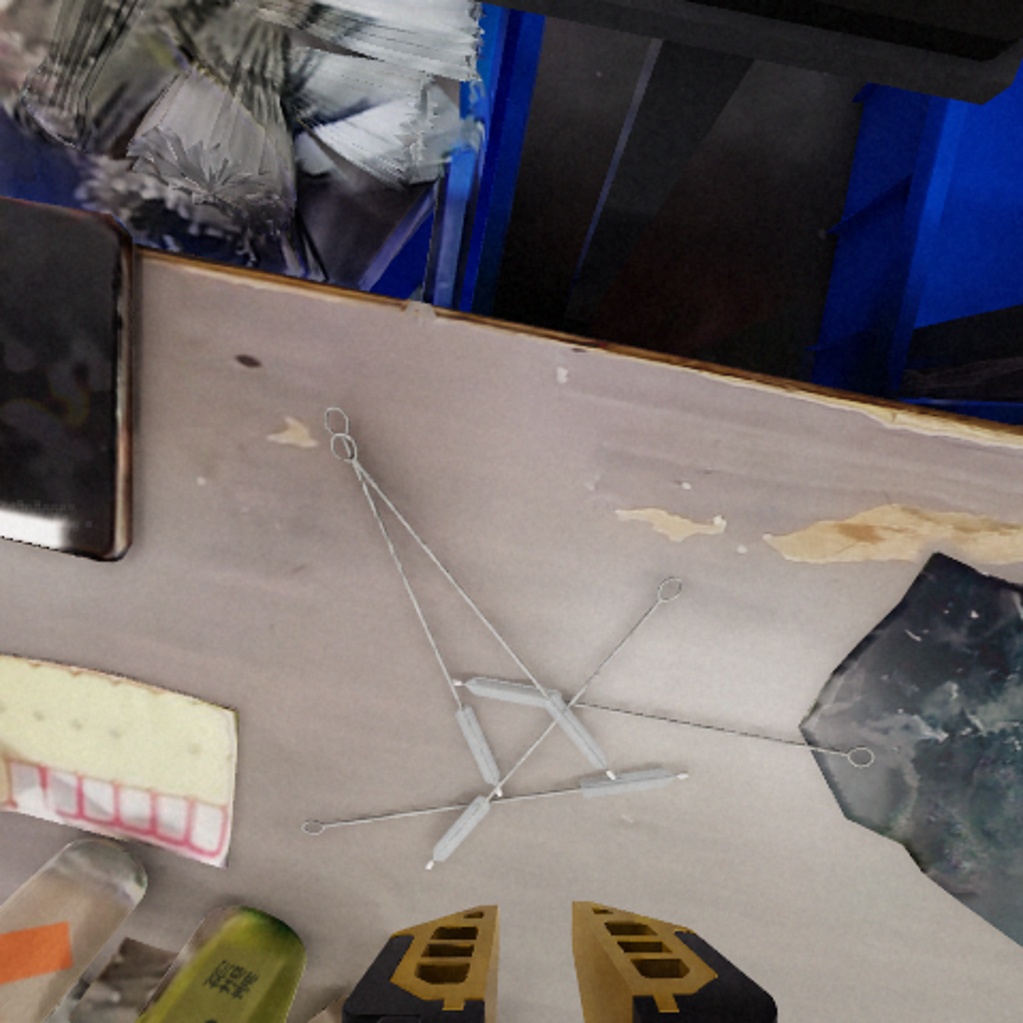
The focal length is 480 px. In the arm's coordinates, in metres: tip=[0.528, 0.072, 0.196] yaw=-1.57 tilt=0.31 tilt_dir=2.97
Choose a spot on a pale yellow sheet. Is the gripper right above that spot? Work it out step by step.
Pale yellow sheet: pixel (67, 772)
Going straight down, the gripper lands at: (532, 693)
Error right in the image ≈ -0.291 m
Error up in the image ≈ -0.070 m
Image right, in the arm's axes = (cos(yaw), sin(yaw)) = (cos(-1.57), sin(-1.57)) = (0.001, -1.000)
Image up, in the arm's axes = (-sin(yaw), cos(yaw)) = (1.000, 0.001)
Move = error right × image right + error up × image up = -0.291 × (0.001, -1.000) + (-0.070) × (1.000, 0.001) = (-0.070, 0.291) m
Target = tip + move = (0.528, 0.072) + (-0.070, 0.291) = (0.458, 0.363) m
Distance to move = √((-0.070)² + 0.291²) = 0.299 m
Lined up (within 0.02 m)? 0.299 ≥ 0.02, so no
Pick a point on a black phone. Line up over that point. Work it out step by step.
Black phone: pixel (54, 441)
Going straight down, the gripper lands at: (532, 693)
Error right in the image ≈ -0.239 m
Error up in the image ≈ 0.135 m
Image right, in the arm's axes = (cos(yaw), sin(yaw)) = (cos(-1.57), sin(-1.57)) = (0.001, -1.000)
Image up, in the arm's axes = (-sin(yaw), cos(yaw)) = (1.000, 0.001)
Move = error right × image right + error up × image up = -0.239 × (0.001, -1.000) + 0.135 × (1.000, 0.001) = (0.135, 0.239) m
Target = tip + move = (0.528, 0.072) + (0.135, 0.239) = (0.663, 0.311) m
Distance to move = √(0.135² + 0.239²) = 0.274 m
Already lined up (within 0.02 m)? 0.274 ≥ 0.02, so no
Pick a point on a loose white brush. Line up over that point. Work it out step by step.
Loose white brush: pixel (594, 750)
Going straight down, the gripper lands at: (532, 693)
Error right in the image ≈ 0.035 m
Error up in the image ≈ -0.029 m
Image right, in the arm's axes = (cos(yaw), sin(yaw)) = (cos(-1.57), sin(-1.57)) = (0.001, -1.000)
Image up, in the arm's axes = (-sin(yaw), cos(yaw)) = (1.000, 0.001)
Move = error right × image right + error up × image up = 0.035 × (0.001, -1.000) + (-0.029) × (1.000, 0.001) = (-0.029, -0.035) m
Target = tip + move = (0.528, 0.072) + (-0.029, -0.035) = (0.499, 0.037) m
Distance to move = √((-0.029)² + (-0.035)²) = 0.045 m
Already lined up (within 0.02 m)? 0.045 ≥ 0.02, so no
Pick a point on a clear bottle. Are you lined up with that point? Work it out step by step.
Clear bottle: pixel (37, 962)
Going straight down, the gripper lands at: (532, 693)
Error right in the image ≈ -0.264 m
Error up in the image ≈ -0.137 m
Image right, in the arm's axes = (cos(yaw), sin(yaw)) = (cos(-1.57), sin(-1.57)) = (0.001, -1.000)
Image up, in the arm's axes = (-sin(yaw), cos(yaw)) = (1.000, 0.001)
Move = error right × image right + error up × image up = -0.264 × (0.001, -1.000) + (-0.137) × (1.000, 0.001) = (-0.137, 0.264) m
Target = tip + move = (0.528, 0.072) + (-0.137, 0.264) = (0.391, 0.336) m
Distance to move = √((-0.137)² + 0.264²) = 0.297 m
Lined up (within 0.02 m)? 0.297 ≥ 0.02, so no
